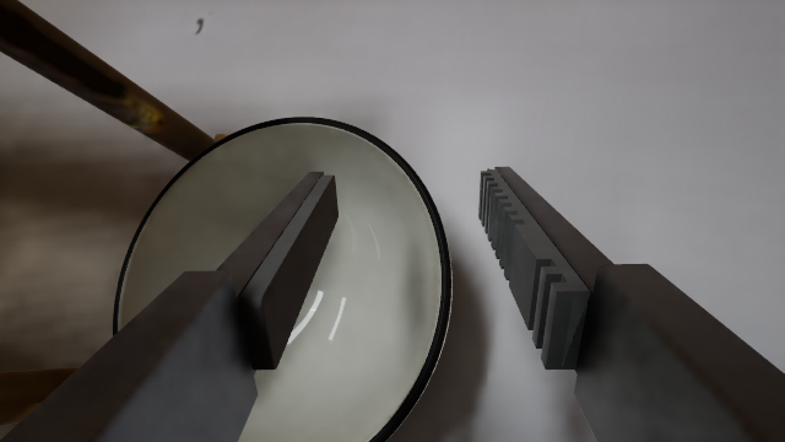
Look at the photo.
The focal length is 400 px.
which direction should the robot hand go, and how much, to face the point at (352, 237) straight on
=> Left 23 millimetres, then down 40 millimetres
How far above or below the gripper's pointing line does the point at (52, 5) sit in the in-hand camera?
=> Up 66 millimetres
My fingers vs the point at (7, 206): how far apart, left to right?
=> Left 255 millimetres
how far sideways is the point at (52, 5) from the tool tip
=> Left 275 millimetres
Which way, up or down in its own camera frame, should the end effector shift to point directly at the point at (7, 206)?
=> Down
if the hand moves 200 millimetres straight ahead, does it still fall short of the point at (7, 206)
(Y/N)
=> N
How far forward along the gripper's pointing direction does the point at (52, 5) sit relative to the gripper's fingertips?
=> Around 244 millimetres
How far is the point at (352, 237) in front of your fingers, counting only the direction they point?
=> Around 58 millimetres
